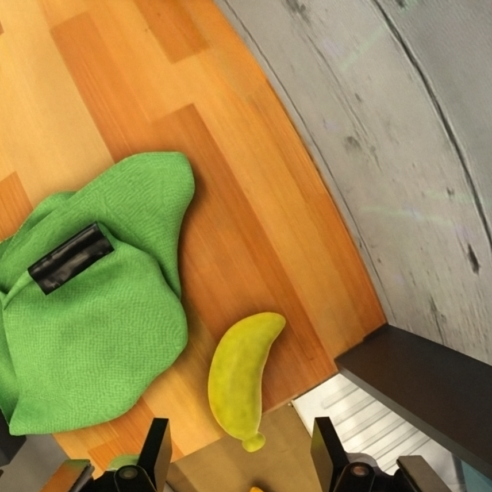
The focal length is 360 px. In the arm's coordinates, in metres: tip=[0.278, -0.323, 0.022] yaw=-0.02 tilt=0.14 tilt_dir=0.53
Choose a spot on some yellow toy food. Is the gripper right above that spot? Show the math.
Yellow toy food: at (239, 407)
Spot straight below the gripper: (233, 398)
Error right in the picture ≈ 0.003 m
Error up in the picture ≈ -0.006 m
Picture right, in the arm's axes = (cos(yaw), sin(yaw)) = (cos(-0.02), sin(-0.02)) = (1.000, -0.020)
Picture up, in the arm's axes = (-sin(yaw), cos(yaw)) = (0.020, 1.000)
Move = error right × picture right + error up × picture up = 0.003 × (1.000, -0.020) + (-0.006) × (0.020, 1.000) = (0.003, -0.006) m
Goal = tip + move = (0.278, -0.323) + (0.003, -0.006) = (0.281, -0.329) m
Distance to move = √(0.003² + (-0.006)²) = 0.007 m
Lined up (within 0.02 m)? 0.007 < 0.02, so yes
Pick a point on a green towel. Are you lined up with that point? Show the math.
Green towel: at (64, 357)
Spot straight below the gripper: (233, 398)
Error right in the picture ≈ -0.098 m
Error up in the picture ≈ 0.021 m
Picture right, in the arm's axes = (cos(yaw), sin(yaw)) = (cos(-0.02), sin(-0.02)) = (1.000, -0.020)
Picture up, in the arm's axes = (-sin(yaw), cos(yaw)) = (0.020, 1.000)
Move = error right × picture right + error up × picture up = -0.098 × (1.000, -0.020) + 0.021 × (0.020, 1.000) = (-0.098, 0.023) m
Goal = tip + move = (0.278, -0.323) + (-0.098, 0.023) = (0.180, -0.300) m
Distance to move = √((-0.098)² + 0.023²) = 0.101 m
Lined up (within 0.02 m)? 0.101 ≥ 0.02, so no
